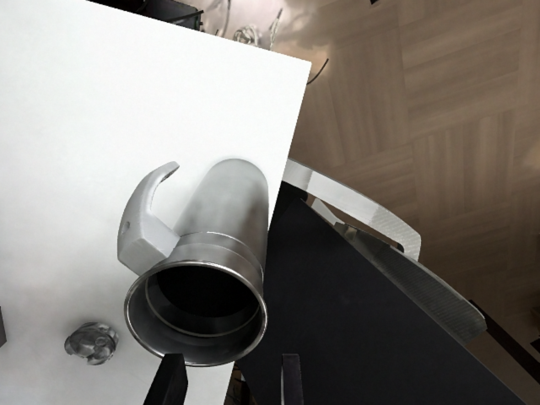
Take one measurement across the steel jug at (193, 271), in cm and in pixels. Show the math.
Actual span ≈ 13.6 cm
Endpoints: (193, 193), (193, 367)
Span in pixels = 367 - 193 = 174 px
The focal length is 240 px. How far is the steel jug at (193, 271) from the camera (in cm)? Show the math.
Depth = focal length × actual span / span in pixels = 240 × 13.6 / 174 = 18.8 cm
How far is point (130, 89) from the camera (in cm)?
30.3
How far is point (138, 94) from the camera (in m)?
0.305
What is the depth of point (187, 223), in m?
0.176
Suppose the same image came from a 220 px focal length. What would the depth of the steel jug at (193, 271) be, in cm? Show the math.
Depth = focal length × actual span / span in pixels = 220 × 13.6 / 174 = 17.2 cm
